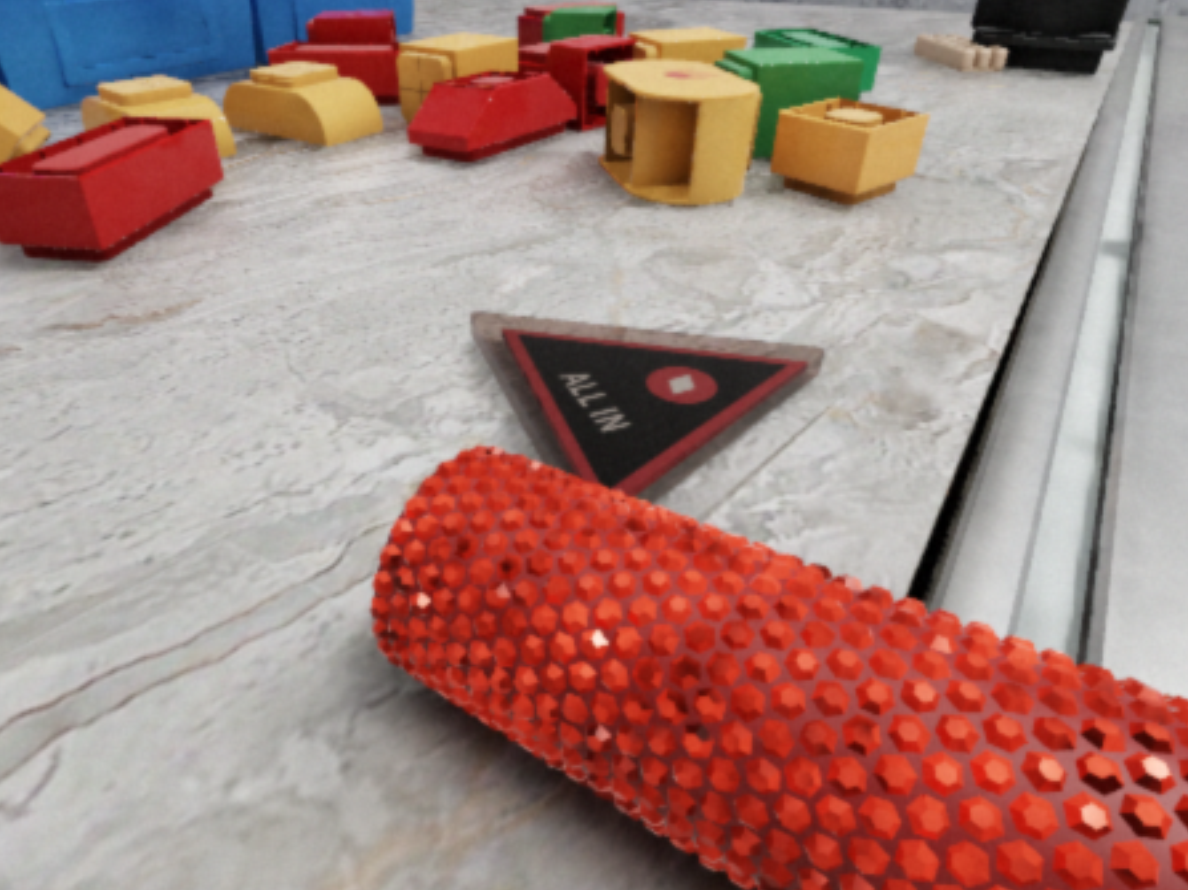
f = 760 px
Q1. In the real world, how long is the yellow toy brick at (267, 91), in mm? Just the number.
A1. 64

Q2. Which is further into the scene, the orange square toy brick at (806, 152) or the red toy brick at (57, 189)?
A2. orange square toy brick

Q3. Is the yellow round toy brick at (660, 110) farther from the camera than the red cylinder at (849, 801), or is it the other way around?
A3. yellow round toy brick

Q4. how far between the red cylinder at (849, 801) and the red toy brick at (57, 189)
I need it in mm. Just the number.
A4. 213

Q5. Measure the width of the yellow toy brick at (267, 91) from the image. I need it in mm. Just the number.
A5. 32

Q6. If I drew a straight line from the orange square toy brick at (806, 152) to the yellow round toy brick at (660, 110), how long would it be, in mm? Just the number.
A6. 48

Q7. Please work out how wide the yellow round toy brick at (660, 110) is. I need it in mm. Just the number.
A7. 49

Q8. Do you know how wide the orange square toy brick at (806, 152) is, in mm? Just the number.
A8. 44

